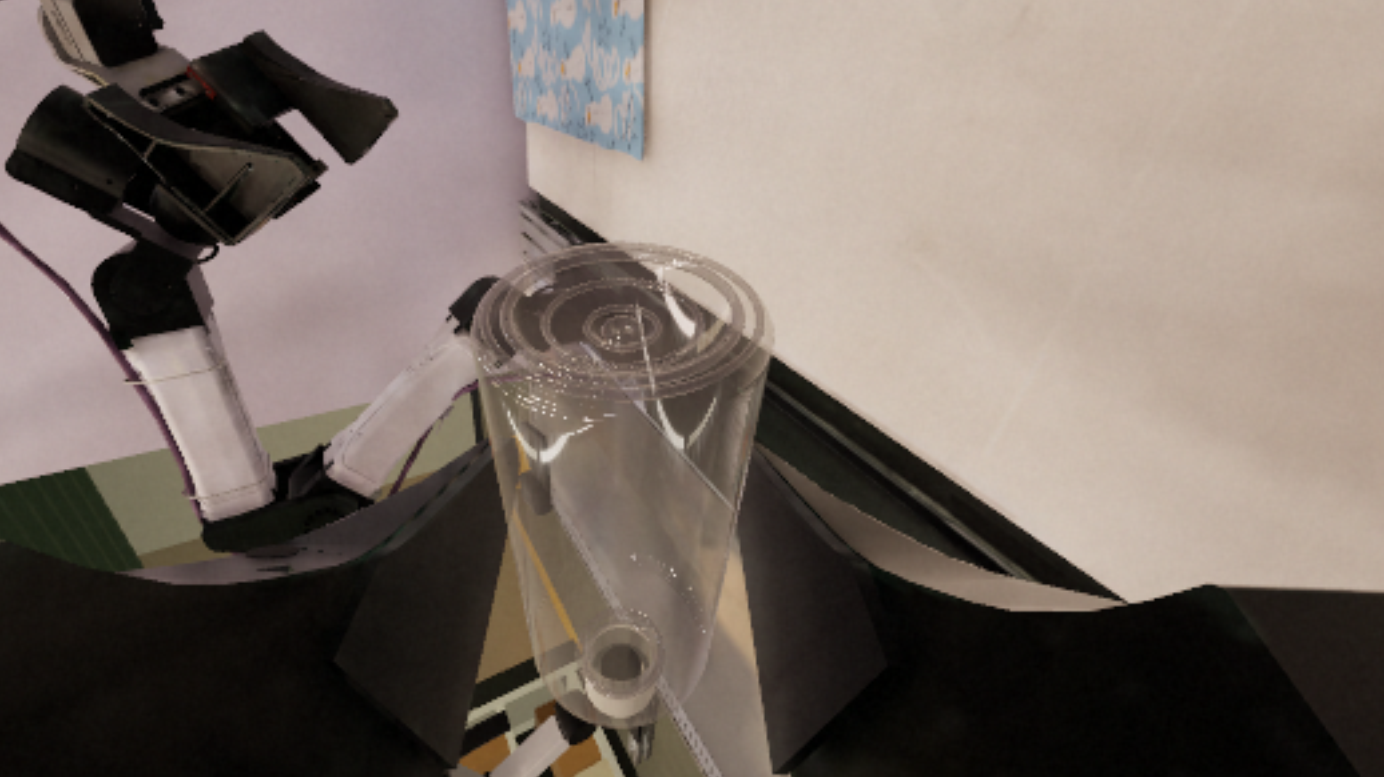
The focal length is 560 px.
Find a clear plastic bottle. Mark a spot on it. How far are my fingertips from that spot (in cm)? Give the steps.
Where the fingertips would meet: pixel (624, 430), depth ≈ 13.7 cm
Clear plastic bottle: pixel (570, 380), depth ≈ 8.7 cm
Forward = object depth - fingertip depth = 8.7 - 13.7 = -5.0 cm
Right of the fingertips ≈ -0.9 cm
Down from the fingertips ≈ -1.4 cm
Straight-line distance = √(forward² + right² + down²) = √((-5.0)² + (-0.9)² + (-1.4)²) = 5.3 cm
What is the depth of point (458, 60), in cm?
73.8
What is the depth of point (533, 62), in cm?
68.1
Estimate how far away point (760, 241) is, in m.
0.403
